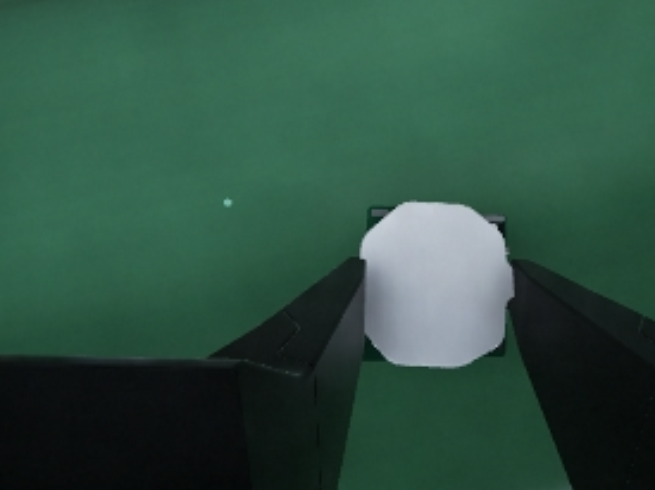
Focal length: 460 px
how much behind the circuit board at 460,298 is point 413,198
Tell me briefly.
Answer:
Estimated 2.2 in.
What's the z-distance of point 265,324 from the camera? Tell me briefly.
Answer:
I'd estimate 2.9 in.
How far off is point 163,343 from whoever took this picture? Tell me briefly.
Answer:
6.3 in or so.
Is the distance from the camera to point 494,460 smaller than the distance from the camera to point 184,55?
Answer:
yes
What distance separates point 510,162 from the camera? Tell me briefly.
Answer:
Maybe 6.2 in.
